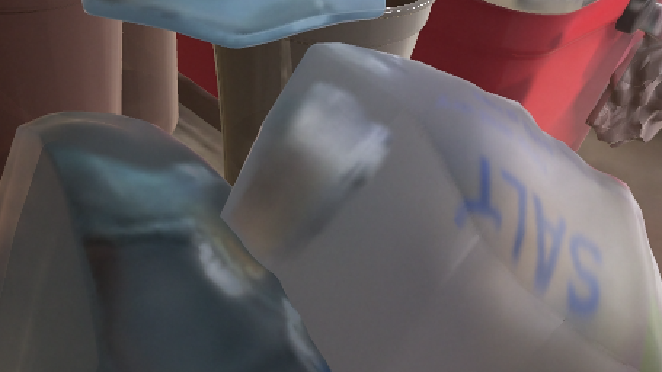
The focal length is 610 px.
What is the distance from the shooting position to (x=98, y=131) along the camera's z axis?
185 mm

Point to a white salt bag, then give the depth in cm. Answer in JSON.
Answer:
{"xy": [495, 252], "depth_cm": 15.9}

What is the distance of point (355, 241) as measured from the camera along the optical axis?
17.3 cm

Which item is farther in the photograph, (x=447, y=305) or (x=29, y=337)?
(x=29, y=337)

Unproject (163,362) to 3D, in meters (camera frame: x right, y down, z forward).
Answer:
(-0.043, 0.045, 0.156)

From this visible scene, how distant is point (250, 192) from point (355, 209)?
0.110ft

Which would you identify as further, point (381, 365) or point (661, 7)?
point (661, 7)

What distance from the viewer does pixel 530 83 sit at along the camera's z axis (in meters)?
0.321

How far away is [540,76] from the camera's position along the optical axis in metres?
0.324

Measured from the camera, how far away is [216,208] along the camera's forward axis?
0.191 meters

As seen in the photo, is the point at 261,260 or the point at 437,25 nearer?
the point at 261,260

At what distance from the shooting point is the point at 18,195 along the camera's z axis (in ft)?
0.639

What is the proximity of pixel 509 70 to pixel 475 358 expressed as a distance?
18.1 cm

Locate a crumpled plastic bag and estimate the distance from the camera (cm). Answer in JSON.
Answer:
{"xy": [643, 86], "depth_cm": 42.8}

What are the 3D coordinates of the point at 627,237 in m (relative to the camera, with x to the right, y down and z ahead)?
(0.094, 0.016, 0.193)

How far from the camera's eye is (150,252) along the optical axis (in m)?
0.166

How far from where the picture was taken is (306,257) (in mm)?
183

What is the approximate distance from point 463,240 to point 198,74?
38.6 cm

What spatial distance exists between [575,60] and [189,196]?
0.845ft
